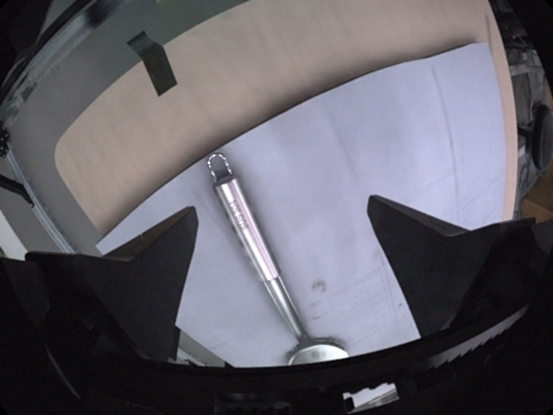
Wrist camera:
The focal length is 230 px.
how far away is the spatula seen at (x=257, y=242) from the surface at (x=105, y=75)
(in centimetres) 90.0
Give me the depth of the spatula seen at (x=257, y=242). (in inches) 7.3
